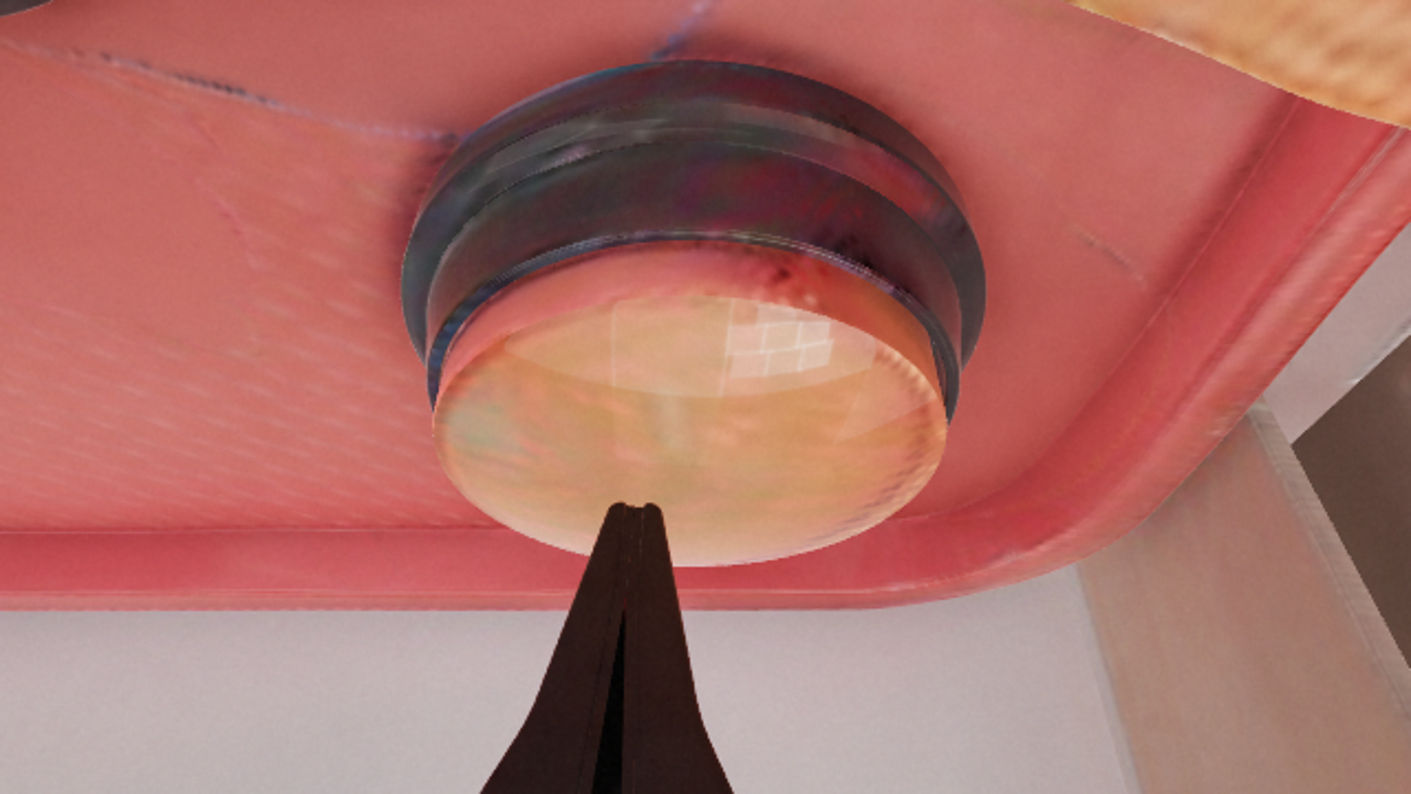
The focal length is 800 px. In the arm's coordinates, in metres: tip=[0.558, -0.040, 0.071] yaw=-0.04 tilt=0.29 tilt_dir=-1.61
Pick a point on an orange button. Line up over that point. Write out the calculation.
Orange button: pixel (830, 296)
Going straight down, the gripper lands at: (644, 475)
Offset right in the picture ≈ 0.021 m
Offset up in the picture ≈ 0.024 m
Picture right, in the arm's axes = (cos(yaw), sin(yaw)) = (cos(-0.04), sin(-0.04)) = (0.999, -0.040)
Picture up, in the arm's axes = (-sin(yaw), cos(yaw)) = (0.040, 0.999)
Move = offset right × picture right + offset up × picture up = 0.021 × (0.999, -0.040) + 0.024 × (0.040, 0.999) = (0.022, 0.023) m
Goal = tip + move = (0.558, -0.040) + (0.022, 0.023) = (0.580, -0.017) m
Distance to move = √(0.022² + 0.023²) = 0.032 m
Lined up before moving (within 0.02 m)? 0.032 ≥ 0.02, so no
